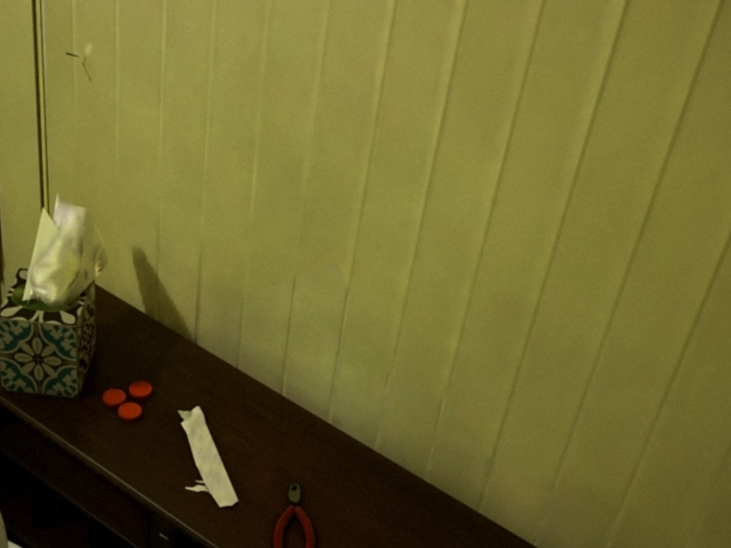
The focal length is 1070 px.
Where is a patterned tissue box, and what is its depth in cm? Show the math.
Location: (54, 354)
Opposite edges: (36, 393), (64, 198)
Span in pixels = √((64 − 36)² + (393 − 198)²) = 197 px
True span ≈ 27.4 cm
Depth = focal length × true span / span in pixels = 1070 × 27.4 / 197 = 148.8 cm
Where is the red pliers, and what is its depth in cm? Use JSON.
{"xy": [278, 540], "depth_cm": 131.2}
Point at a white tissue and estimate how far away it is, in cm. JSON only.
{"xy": [205, 460], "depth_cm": 141.3}
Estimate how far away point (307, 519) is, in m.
1.345
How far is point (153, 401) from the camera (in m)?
1.496
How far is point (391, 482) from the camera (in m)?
1.427
